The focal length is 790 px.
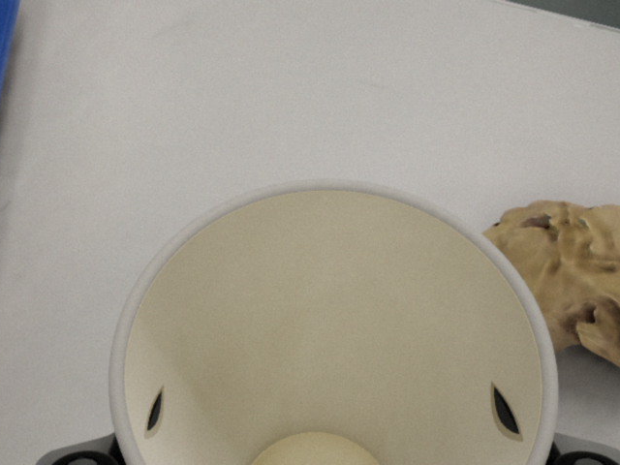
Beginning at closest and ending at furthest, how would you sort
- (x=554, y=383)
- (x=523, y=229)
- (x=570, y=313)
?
(x=554, y=383) < (x=570, y=313) < (x=523, y=229)

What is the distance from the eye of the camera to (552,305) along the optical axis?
30.7cm

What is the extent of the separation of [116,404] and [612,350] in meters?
0.230

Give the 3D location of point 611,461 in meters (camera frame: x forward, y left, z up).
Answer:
(0.130, -0.049, -0.037)

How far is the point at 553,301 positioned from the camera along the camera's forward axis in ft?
1.009

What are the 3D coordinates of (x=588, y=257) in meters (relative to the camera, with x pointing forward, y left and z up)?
(0.314, -0.110, -0.010)

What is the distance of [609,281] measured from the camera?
308 mm

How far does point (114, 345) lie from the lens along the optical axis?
140 millimetres

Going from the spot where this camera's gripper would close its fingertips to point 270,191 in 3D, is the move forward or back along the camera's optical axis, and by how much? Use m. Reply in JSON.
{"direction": "back", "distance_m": 0.021}

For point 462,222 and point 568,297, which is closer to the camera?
point 462,222

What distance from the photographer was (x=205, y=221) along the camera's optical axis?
0.155 metres

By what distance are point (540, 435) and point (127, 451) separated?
0.068 meters

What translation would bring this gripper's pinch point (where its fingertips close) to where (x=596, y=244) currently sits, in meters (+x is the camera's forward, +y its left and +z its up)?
(0.133, -0.109, 0.032)

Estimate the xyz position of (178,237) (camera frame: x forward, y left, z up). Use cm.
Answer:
(15.2, 2.5, -0.1)

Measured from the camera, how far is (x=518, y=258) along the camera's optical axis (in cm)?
31.8

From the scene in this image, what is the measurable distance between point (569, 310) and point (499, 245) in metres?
0.039

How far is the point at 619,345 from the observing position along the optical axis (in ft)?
1.011

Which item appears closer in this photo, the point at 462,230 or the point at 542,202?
the point at 462,230

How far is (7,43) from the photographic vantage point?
397 millimetres

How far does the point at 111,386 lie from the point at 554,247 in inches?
8.86

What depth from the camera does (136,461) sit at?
128 millimetres

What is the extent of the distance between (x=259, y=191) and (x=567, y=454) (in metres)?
0.075

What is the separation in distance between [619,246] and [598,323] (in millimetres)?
33

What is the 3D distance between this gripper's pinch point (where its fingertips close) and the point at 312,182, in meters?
0.051

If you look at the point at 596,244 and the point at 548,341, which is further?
the point at 596,244

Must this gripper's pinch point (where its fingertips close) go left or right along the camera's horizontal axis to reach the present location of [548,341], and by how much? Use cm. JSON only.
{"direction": "right", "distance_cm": 3.9}

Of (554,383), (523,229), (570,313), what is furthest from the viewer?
(523,229)
